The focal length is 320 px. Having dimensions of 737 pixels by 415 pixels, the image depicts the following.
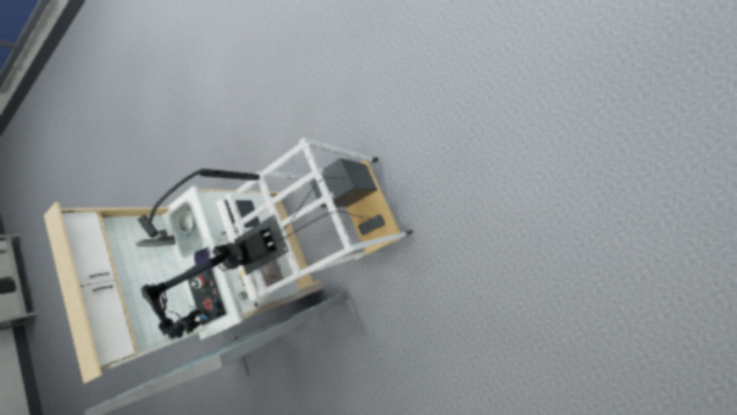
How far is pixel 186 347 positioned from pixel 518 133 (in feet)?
9.18

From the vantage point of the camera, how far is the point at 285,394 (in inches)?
82.04

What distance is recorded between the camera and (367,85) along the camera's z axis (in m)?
1.79

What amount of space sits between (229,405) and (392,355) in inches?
56.27

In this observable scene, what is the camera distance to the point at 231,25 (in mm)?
2257

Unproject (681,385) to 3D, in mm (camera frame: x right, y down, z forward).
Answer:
(1194, 678, 1214)

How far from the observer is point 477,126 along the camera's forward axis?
5.018ft

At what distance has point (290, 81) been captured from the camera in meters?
2.03

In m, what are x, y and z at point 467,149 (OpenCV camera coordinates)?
(0.481, -0.284, 1.552)

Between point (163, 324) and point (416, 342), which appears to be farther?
point (416, 342)

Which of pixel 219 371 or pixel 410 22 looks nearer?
pixel 410 22

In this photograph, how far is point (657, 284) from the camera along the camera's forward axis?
1.24 m

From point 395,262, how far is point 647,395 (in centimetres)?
115.5

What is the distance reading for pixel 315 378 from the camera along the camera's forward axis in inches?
77.72

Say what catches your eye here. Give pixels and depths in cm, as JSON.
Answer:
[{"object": "cupboard door", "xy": [104, 306], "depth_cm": 118.2}]

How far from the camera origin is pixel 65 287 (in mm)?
1142

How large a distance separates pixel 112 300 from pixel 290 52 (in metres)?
1.64

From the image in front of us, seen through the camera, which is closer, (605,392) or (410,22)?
(605,392)
